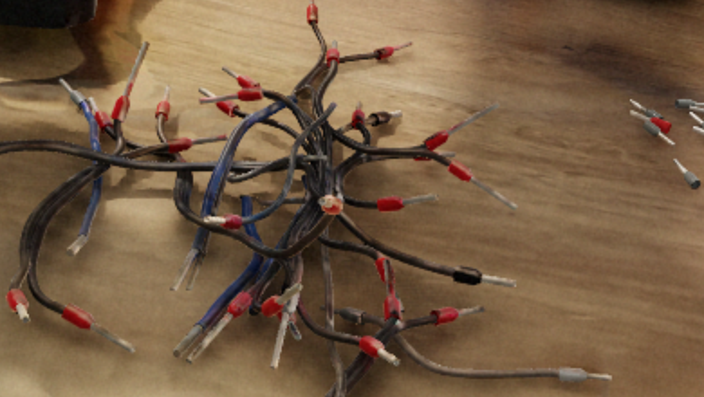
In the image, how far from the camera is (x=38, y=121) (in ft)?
1.249

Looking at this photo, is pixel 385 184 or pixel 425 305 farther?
pixel 385 184

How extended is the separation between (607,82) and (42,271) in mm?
220

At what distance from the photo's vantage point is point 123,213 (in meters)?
0.344

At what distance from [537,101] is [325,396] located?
0.179 m

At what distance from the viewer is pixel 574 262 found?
1.138ft

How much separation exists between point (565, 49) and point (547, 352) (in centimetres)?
18.4

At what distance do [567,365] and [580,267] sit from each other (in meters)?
0.044

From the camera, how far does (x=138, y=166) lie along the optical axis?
352 mm

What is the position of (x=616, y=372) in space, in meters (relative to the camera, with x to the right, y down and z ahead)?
(0.066, 0.043, 0.307)

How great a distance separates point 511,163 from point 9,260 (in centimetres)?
15.4

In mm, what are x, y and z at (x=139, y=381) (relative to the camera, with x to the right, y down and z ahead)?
(-48, 42, 287)

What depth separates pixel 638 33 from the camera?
1.599 feet

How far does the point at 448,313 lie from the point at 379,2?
202mm

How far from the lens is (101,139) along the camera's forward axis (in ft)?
1.233

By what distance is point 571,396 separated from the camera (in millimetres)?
298

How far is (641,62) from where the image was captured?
46.5 cm

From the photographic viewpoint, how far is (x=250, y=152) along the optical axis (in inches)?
14.91

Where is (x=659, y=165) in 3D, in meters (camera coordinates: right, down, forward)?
(0.099, -0.011, 0.400)
